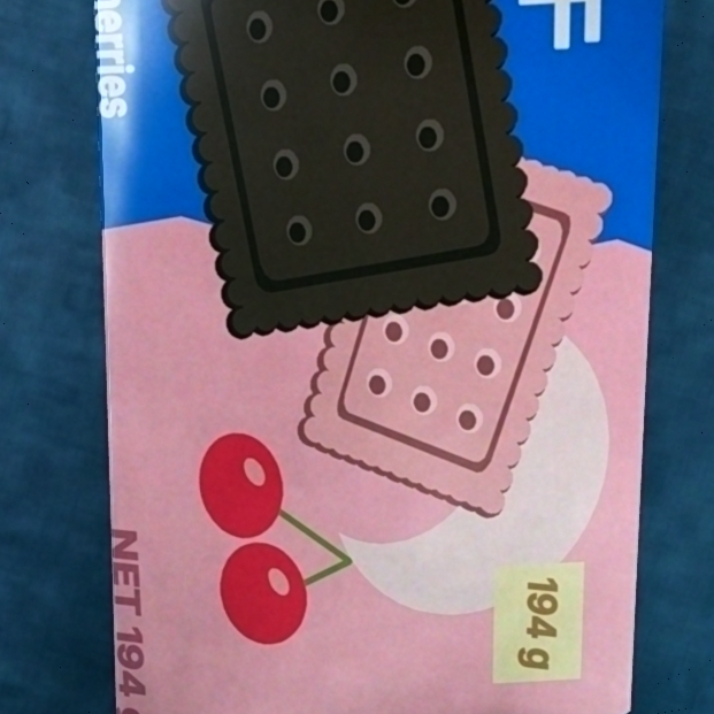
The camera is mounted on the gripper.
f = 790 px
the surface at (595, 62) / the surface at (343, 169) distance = 4.7cm
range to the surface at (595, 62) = 13.2cm
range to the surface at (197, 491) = 13.7cm
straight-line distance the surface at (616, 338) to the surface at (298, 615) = 7.5cm
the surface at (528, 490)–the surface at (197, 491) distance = 5.9cm
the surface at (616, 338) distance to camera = 14.1cm
